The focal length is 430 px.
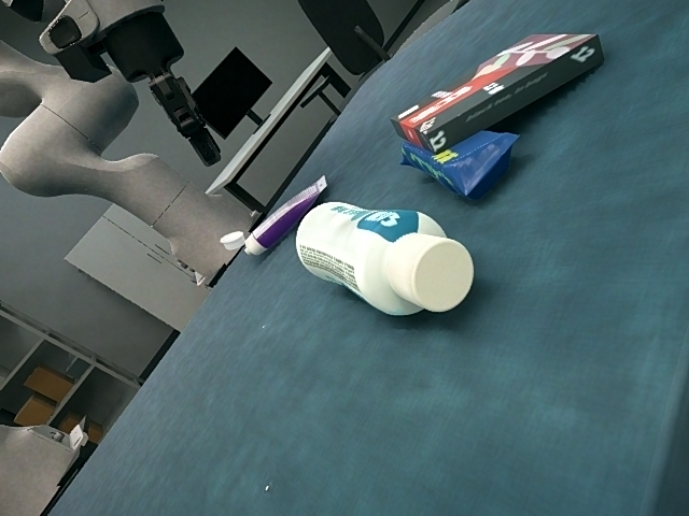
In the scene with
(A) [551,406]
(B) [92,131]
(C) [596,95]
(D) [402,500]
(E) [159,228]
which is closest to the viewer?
(A) [551,406]

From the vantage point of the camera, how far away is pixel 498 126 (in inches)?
13.74

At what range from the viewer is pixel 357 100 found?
0.861m

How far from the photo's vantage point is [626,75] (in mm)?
267

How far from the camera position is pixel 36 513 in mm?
642

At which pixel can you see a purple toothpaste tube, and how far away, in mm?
(278,224), 602 mm

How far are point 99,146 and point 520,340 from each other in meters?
0.754

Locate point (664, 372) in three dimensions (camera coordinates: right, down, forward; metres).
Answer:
(0.110, 0.039, 0.147)

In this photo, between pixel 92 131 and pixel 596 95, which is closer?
pixel 596 95

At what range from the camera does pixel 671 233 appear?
178 millimetres

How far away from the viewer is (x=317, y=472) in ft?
0.812

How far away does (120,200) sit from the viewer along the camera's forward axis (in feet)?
2.412

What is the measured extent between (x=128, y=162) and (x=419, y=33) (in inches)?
32.74

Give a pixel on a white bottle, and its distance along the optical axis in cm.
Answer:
(354, 234), 25.6 cm

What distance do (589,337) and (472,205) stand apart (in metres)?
0.146

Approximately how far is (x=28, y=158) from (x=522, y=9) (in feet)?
2.357

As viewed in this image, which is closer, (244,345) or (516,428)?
(516,428)

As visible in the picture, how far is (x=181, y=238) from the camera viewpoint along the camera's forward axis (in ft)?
2.530

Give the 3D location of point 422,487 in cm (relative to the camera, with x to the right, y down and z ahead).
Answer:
(3.4, 10.1, 18.9)
